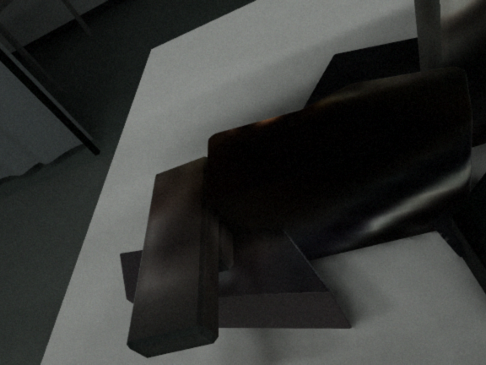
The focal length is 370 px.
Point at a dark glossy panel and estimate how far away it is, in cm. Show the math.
Location: (299, 166)
Edge pixels: (206, 201), (471, 139)
Size in the image = sqrt((471 - 206)**2 + (201 - 139)**2) = 272 px
True size ~ 16.7 cm
Distance = focal length * true size / size in the image = 370 * 16.7 / 272 = 22.7 cm
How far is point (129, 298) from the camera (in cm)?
28.4
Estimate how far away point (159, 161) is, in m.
0.504
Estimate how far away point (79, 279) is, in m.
0.418
